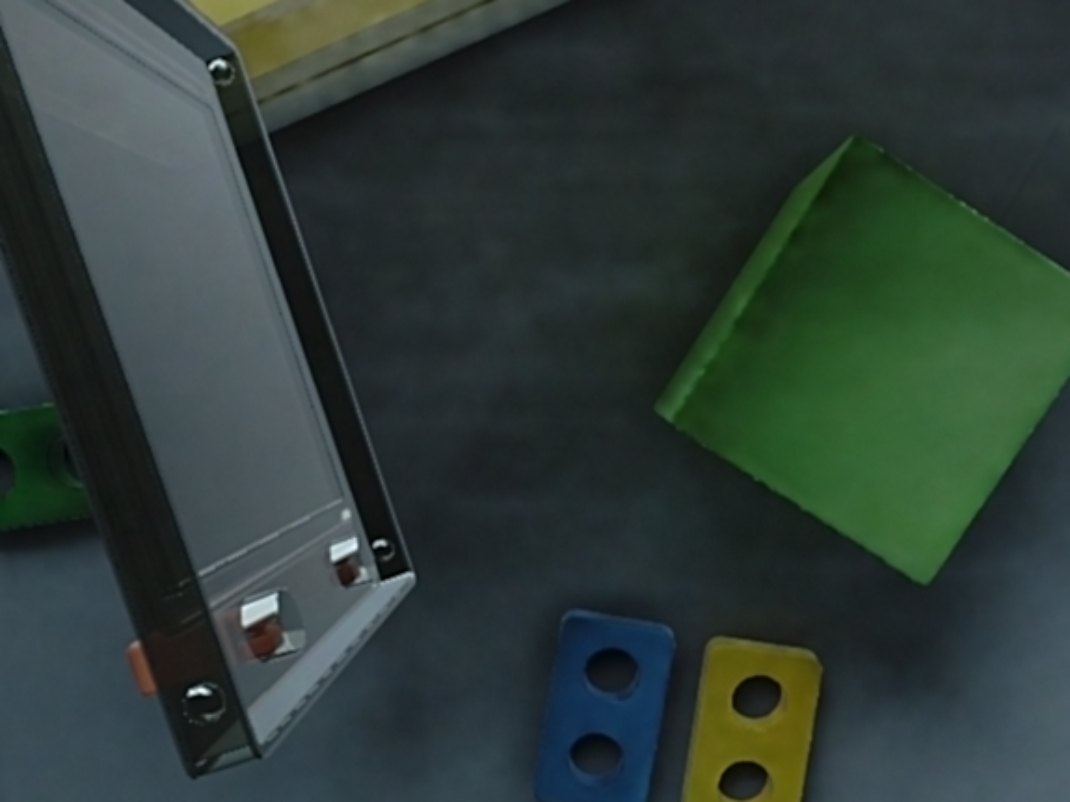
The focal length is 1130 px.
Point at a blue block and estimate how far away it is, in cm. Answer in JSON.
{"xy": [635, 726], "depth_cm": 25.7}
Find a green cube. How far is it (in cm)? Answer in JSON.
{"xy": [856, 361], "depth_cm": 19.6}
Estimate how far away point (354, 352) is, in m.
0.26
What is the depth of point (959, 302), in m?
0.20
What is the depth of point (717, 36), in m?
0.25
